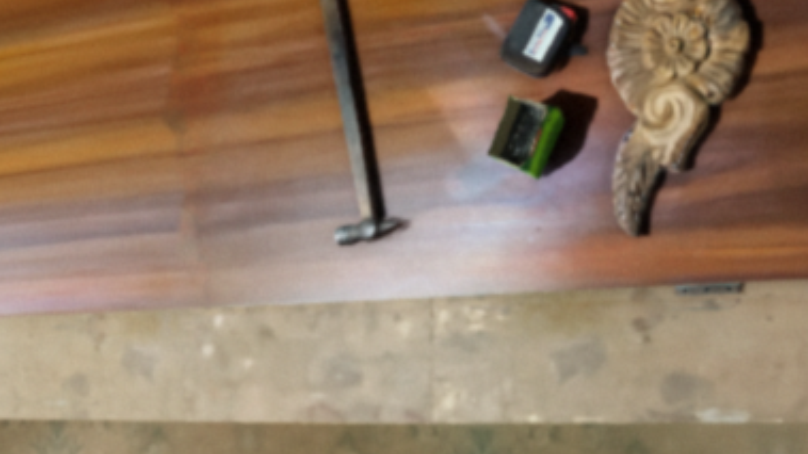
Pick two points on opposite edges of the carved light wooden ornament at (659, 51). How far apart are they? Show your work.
Actual size ~ 15.5 cm
Opposite edges: (607, 53), (750, 49)
Size in pixels = sqrt((750 - 607)**2 + (53 - 49)**2) = 143 px
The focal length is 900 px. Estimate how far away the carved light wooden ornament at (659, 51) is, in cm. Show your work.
Distance from the camera = focal length * actual size / size in pixels = 900 * 15.5 / 143 = 97.6 cm
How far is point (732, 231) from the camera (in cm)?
102.0
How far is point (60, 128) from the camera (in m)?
1.403
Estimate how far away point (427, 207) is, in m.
1.165
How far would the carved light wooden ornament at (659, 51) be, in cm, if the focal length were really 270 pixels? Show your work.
Distance from the camera = focal length * actual size / size in pixels = 270 * 15.5 / 143 = 29.3 cm
